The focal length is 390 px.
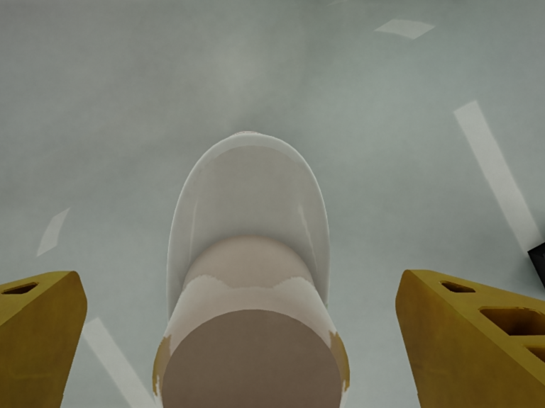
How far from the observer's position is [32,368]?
0.075 meters

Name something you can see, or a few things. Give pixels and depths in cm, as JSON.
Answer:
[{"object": "bottle", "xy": [287, 207], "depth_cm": 8.5}]

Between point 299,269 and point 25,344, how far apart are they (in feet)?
0.180

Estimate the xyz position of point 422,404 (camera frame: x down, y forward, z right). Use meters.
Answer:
(0.045, 0.089, 0.034)

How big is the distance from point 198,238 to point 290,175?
0.080 ft

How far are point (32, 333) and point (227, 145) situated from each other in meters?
0.055

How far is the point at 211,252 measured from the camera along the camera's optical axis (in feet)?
0.262

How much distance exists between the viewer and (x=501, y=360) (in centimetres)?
6.2

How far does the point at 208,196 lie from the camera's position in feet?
0.275

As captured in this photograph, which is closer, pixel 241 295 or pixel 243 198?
pixel 241 295

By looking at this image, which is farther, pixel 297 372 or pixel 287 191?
pixel 287 191

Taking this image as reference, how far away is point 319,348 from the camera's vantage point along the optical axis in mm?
54

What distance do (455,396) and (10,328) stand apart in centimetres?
8.4

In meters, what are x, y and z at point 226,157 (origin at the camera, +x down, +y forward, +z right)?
(-0.010, 0.084, -0.010)

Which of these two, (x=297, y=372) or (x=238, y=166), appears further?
(x=238, y=166)

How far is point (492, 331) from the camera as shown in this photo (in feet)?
0.220

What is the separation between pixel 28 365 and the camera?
74 millimetres

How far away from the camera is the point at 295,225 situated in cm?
8.6
